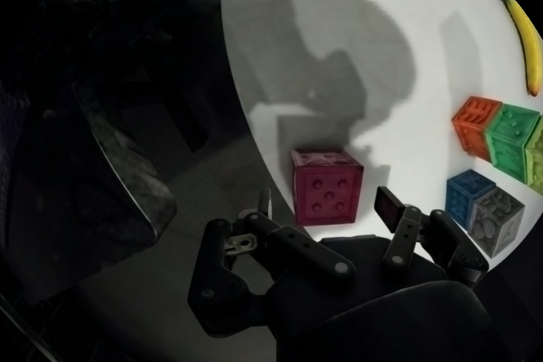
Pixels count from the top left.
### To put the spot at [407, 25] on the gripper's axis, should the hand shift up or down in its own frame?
Up.

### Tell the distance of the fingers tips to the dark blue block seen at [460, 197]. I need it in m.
Approximately 0.194 m.

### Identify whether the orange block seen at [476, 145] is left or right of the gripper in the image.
Right.

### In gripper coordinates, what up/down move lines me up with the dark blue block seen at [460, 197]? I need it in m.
Down 0.018 m.

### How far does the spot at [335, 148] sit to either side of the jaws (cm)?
Right 2.0 cm.

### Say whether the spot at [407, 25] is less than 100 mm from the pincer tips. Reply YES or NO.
NO.

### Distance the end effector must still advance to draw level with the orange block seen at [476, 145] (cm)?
Approximately 1.9 cm.

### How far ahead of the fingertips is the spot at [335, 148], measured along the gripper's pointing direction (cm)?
Approximately 4.5 cm.

